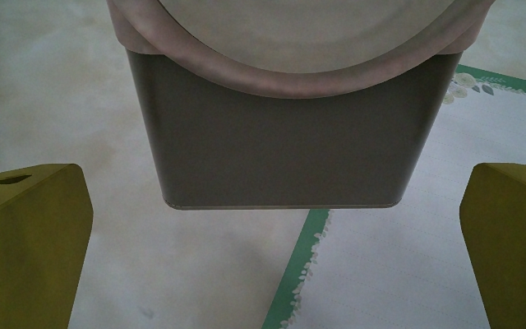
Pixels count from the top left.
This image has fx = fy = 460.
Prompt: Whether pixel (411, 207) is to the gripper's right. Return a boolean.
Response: true

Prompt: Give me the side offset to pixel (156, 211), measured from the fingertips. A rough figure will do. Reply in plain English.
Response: It's 5 cm left.

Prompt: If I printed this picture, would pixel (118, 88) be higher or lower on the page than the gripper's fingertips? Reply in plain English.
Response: In the picture, pixel (118, 88) appears higher than the gripper's fingertips.

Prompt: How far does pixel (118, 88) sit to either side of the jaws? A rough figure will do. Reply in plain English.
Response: Should be 9 cm left.

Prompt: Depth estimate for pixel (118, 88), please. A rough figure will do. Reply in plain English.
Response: Depth: 27 cm.

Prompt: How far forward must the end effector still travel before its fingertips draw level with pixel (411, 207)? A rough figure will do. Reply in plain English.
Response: Around 9 cm to go.

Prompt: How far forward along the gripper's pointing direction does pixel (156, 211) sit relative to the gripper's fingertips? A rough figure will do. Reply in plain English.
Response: 9 cm more.

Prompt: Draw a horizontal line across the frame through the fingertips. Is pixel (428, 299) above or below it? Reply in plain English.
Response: In the frame, pixel (428, 299) is below the fingertips.

